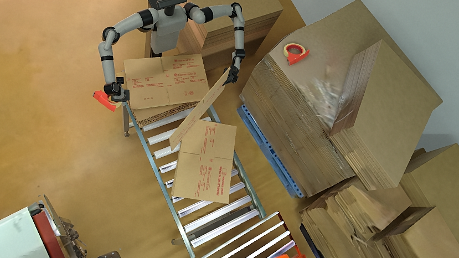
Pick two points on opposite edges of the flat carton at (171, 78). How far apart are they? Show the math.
Real size ~ 52.9 cm
Edge pixels: (126, 85), (205, 74)
Size in pixels = sqrt((205 - 126)**2 + (85 - 74)**2) = 80 px
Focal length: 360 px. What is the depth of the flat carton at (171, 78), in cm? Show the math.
Distance from the camera = focal length * real size / size in pixels = 360 * 52.9 / 80 = 238.1 cm
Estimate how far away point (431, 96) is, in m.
2.39
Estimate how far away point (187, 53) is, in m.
2.49
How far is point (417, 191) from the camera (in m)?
2.53
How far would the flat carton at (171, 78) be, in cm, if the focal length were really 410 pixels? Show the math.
Distance from the camera = focal length * real size / size in pixels = 410 * 52.9 / 80 = 271.1 cm
